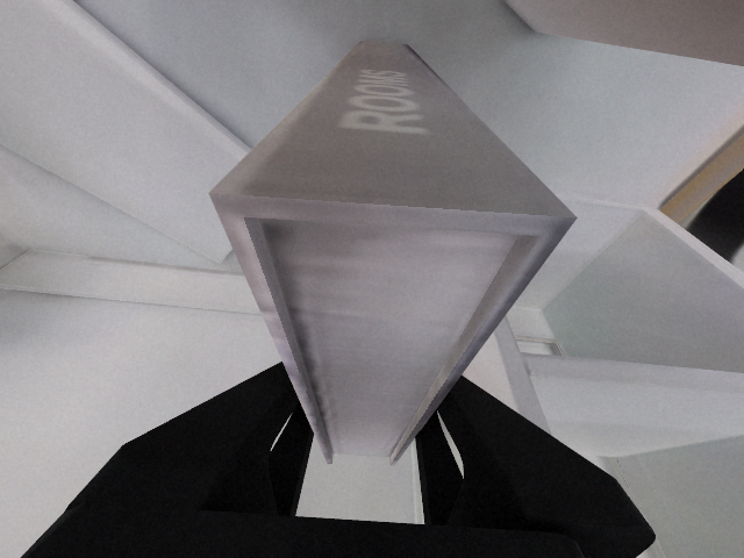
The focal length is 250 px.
<question>Is the grey book small enough across to fit a 2.8 cm opening? Write 1 for yes and 0 for no.</question>
<answer>0</answer>
<question>How far into the scene is the grey book, counting from the camera?</question>
<answer>Approx. 3.2 cm.</answer>
